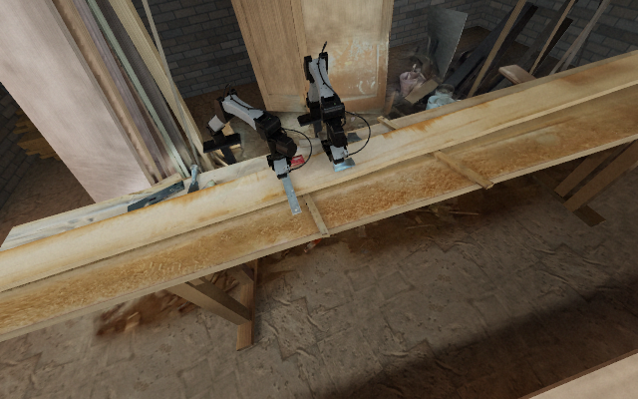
Looking at the leaning board at (96, 31) and the pale plank at (560, 98), the one further back is the leaning board.
The z-distance from the camera to the wooden batten at (444, 157) is 110cm.
The camera depth at the spot at pixel (246, 201) is 103cm.
In the depth comparison of the spot at pixel (348, 110) and the spot at pixel (49, 47), the closer one is the spot at pixel (49, 47).
Between the wooden batten at (444, 157) and the leaning board at (96, 31), the distance is 210cm.
The distance between the lens and the spot at pixel (30, 44) is 141cm.
As far as I can tell, the spot at pixel (159, 269) is 94cm from the camera.
The depth of the spot at pixel (368, 75) is 235cm.
